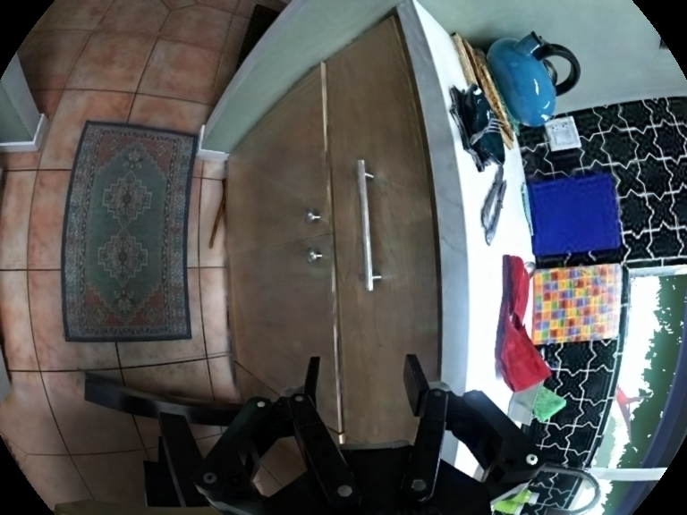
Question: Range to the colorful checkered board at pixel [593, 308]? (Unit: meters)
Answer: Depth: 0.539 m.

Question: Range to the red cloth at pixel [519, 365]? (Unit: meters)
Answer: Depth: 0.327 m.

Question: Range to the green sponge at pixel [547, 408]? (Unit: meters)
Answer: Depth: 0.392 m.

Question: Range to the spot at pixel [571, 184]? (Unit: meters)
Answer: Depth: 0.583 m.

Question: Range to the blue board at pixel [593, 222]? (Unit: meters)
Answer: Depth: 0.545 m.

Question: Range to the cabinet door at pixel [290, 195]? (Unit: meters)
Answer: Depth: 0.574 m.

